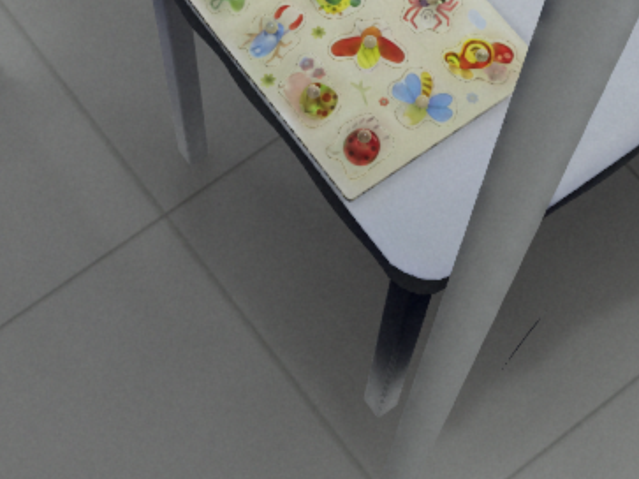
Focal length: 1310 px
### Depth to the spot at (275, 6), please. Reply in plain English.
That's 1.22 m.

### Would you say the spot at (507, 157) is behind the spot at (303, 125), depth-wise, from the camera's view? (Y/N)
N.

### From where this photo was taken, how far away is the spot at (460, 2)? Reply in plain English.
Somewhere near 1.23 m.

### Estimate the real-world distance between the spot at (507, 157) and the spot at (344, 184). Reply in plain English.
Close to 0.78 m.

### i need the depth for the spot at (252, 39)
Reply in plain English.
1.21 m from the camera.

### Give me the range from the camera to the spot at (344, 184). Reply in plain English.
Looks like 1.16 m.

